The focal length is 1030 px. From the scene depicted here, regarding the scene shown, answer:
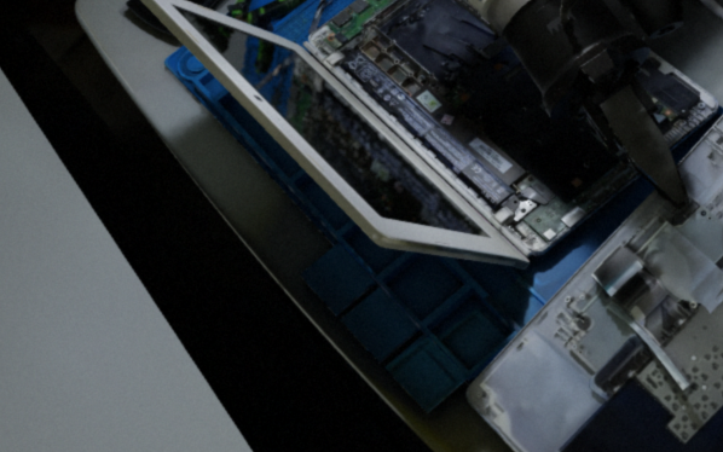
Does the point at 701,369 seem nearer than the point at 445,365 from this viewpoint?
Yes

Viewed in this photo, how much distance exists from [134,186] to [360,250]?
3.422ft

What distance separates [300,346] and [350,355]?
2.614 ft

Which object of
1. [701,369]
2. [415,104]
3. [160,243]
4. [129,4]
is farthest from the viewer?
[160,243]

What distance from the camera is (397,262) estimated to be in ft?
2.61

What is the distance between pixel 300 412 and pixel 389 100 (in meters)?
0.77

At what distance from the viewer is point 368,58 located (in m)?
0.89

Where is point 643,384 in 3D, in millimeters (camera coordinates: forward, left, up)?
(677, -186, -105)

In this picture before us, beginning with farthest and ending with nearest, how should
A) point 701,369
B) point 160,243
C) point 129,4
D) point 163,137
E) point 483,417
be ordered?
point 160,243 > point 129,4 > point 163,137 > point 483,417 > point 701,369

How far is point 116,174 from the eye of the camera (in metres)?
1.80

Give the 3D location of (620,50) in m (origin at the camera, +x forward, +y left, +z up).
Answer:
(0.672, -0.169, 0.115)

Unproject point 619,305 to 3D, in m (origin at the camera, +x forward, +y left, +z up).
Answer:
(0.690, -0.173, -0.053)

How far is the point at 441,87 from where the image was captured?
0.87m

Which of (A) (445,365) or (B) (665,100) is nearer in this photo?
(A) (445,365)

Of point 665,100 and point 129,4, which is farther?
point 129,4

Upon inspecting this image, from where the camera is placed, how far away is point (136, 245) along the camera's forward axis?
5.648ft

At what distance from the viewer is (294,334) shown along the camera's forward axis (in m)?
1.58

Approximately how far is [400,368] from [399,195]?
132 mm

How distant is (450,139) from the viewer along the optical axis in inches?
32.65

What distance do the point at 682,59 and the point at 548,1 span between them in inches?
8.41

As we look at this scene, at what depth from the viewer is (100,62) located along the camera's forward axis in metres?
1.94

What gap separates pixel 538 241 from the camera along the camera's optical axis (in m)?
0.78

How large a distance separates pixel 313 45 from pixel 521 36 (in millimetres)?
260
